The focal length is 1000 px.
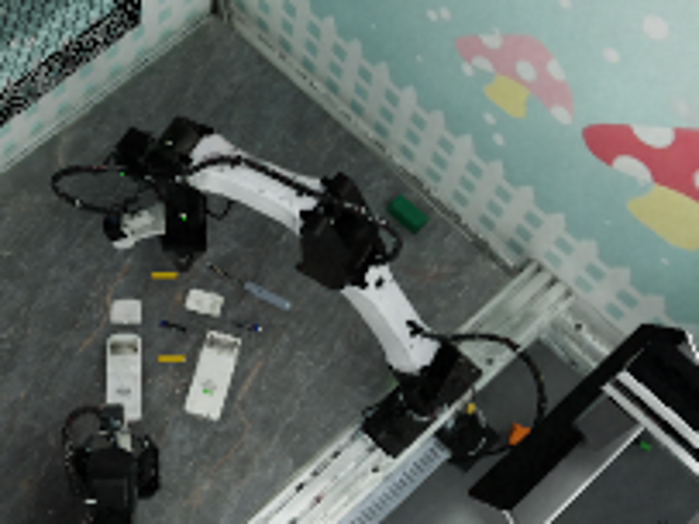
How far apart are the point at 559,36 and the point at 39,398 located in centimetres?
88.9

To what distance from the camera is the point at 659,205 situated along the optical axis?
1.423m

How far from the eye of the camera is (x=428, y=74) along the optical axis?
158.8 cm

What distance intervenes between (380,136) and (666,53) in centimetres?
64.1

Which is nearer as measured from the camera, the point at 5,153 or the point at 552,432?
the point at 552,432

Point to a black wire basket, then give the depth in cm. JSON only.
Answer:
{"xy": [132, 15], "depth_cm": 136.2}

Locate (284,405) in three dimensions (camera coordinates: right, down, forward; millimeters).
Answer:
(-102, 219, 1542)

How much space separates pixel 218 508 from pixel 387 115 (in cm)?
72.0

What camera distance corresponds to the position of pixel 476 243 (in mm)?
1716

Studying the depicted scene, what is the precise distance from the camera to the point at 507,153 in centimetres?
157.7

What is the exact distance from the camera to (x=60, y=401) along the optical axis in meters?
1.487

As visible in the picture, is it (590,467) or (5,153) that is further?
(5,153)

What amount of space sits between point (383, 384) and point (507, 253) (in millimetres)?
335

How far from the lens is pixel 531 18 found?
4.453 ft

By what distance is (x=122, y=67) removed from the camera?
178.6 cm

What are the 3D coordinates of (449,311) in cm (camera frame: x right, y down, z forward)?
(15.2, 8.1, 165.4)

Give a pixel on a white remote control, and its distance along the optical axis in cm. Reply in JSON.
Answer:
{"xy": [201, 391], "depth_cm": 151.3}

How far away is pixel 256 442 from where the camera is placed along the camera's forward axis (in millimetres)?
1510
